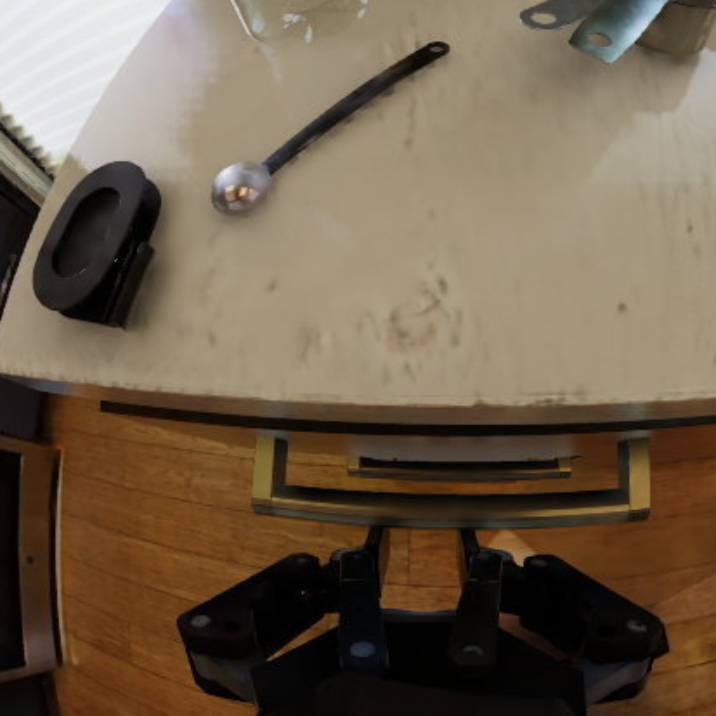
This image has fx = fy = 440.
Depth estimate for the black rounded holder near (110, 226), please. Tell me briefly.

Roughly 144 mm from the viewpoint.

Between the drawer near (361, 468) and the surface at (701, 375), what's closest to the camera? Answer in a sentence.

The surface at (701, 375) is closer.

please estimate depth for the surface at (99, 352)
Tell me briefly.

About 142 mm from the camera.

